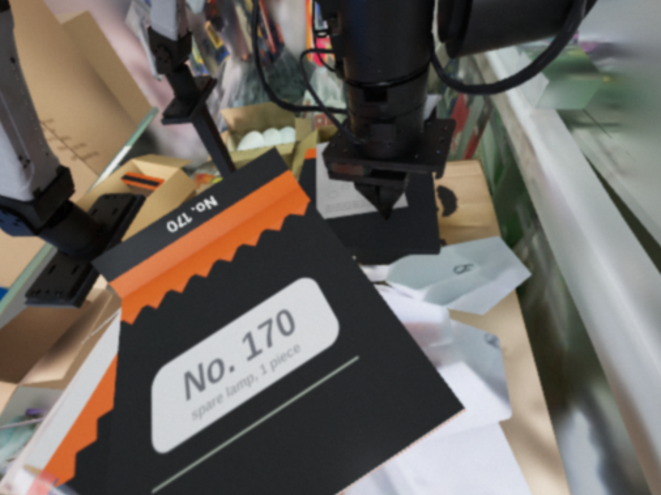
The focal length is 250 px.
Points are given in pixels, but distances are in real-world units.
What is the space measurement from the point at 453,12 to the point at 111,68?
149.4cm

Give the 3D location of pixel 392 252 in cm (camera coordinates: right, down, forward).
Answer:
(6.6, 0.4, 28.6)

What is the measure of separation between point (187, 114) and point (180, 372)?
2.063ft

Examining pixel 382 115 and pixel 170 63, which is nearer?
pixel 382 115

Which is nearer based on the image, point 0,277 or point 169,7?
point 169,7

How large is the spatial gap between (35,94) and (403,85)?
1.23m

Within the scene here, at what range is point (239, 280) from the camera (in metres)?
0.18

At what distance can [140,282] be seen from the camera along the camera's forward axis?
207 millimetres

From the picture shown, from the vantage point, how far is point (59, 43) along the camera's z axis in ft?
2.60

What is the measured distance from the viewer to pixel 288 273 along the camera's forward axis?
172mm

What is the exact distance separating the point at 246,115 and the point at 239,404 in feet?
3.70

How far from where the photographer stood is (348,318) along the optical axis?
14.5cm

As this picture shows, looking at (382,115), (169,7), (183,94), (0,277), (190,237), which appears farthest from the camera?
(0,277)

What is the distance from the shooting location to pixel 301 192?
211 millimetres

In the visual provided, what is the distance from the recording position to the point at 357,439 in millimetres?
117

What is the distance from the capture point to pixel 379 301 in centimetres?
14.5

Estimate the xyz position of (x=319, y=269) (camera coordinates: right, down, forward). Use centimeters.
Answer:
(-0.9, 1.4, 16.7)

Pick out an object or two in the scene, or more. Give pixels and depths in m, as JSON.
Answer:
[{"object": "brown carton", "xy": [110, 71], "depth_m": 0.993}]
